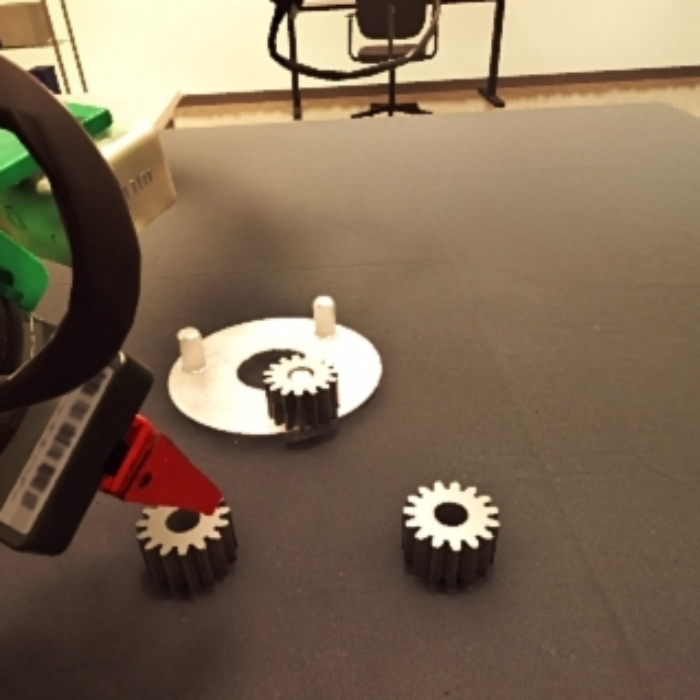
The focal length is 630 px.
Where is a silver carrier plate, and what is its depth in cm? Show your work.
Position in the image: (235, 404)
Edges: (171, 401), (375, 353)
Apparent span = √((375 - 171)² + (401 - 353)²) = 210 px
Actual span ≈ 13.6 cm
Depth = focal length × actual span / apparent span = 630 × 13.6 / 210 = 40.8 cm
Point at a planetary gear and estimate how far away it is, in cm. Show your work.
Position in the image: (205, 547)
Edges: (140, 552), (236, 542)
Apparent span = √((236 - 140)² + (552 - 542)²) = 97 px
Actual span ≈ 4.2 cm
Depth = focal length × actual span / apparent span = 630 × 4.2 / 97 = 27.3 cm
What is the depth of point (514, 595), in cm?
27.2
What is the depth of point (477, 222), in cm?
61.6
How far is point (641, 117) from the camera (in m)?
0.912
